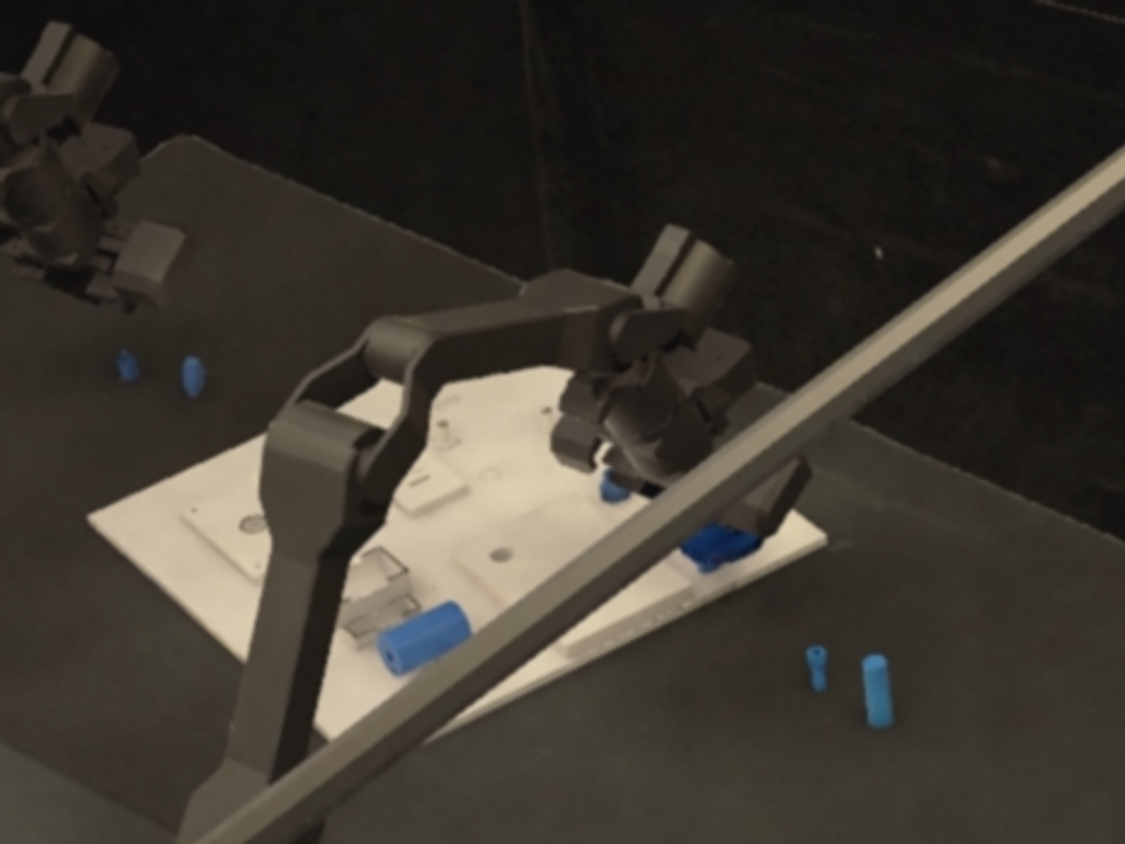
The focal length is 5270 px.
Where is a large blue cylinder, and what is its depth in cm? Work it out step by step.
Pixel: (442, 639)
Edge pixels: (383, 659), (467, 617)
Span in pixels = sqrt((467 - 383)^2 + (659 - 617)^2) = 94 px
Actual span: about 6.5 cm
Depth = focal length * actual span / span in pixels = 5270 * 6.5 / 94 = 364.4 cm
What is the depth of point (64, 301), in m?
4.054
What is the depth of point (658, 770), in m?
3.523
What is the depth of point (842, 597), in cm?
365.7
